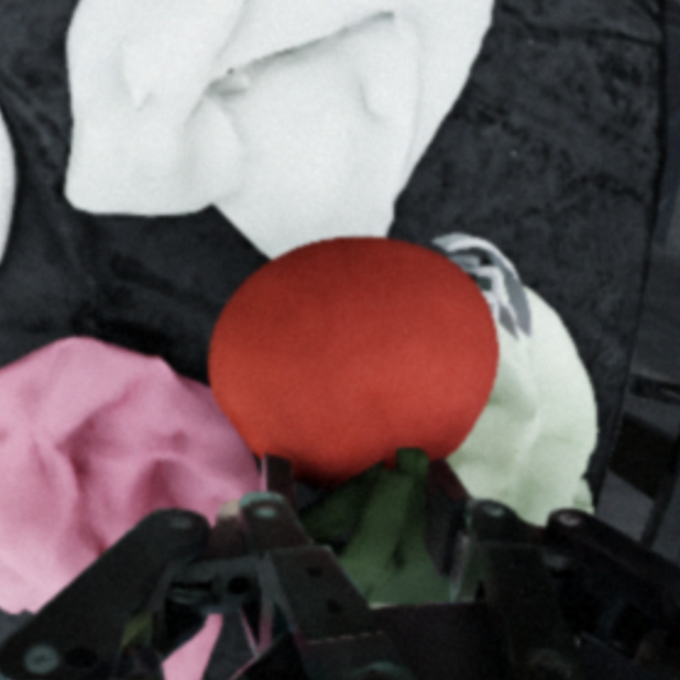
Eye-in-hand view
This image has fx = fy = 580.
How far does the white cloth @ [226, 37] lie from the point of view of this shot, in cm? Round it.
22 cm.
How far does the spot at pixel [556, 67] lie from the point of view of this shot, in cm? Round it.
31 cm.
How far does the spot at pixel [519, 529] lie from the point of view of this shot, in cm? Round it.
12 cm.
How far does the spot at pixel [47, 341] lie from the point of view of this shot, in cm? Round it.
28 cm.
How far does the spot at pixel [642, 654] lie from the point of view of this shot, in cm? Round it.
9 cm.
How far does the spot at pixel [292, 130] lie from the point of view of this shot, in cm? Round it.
28 cm.
